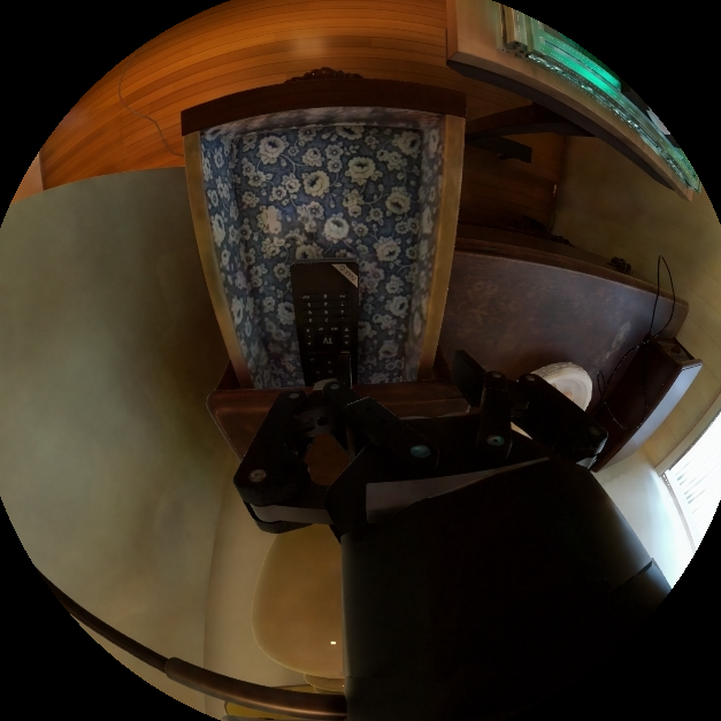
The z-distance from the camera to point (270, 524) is 3 in.
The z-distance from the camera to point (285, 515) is 3 in.
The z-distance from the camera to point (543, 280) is 11 in.
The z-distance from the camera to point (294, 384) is 12 in.
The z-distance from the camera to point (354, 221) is 8 in.
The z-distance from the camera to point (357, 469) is 3 in.
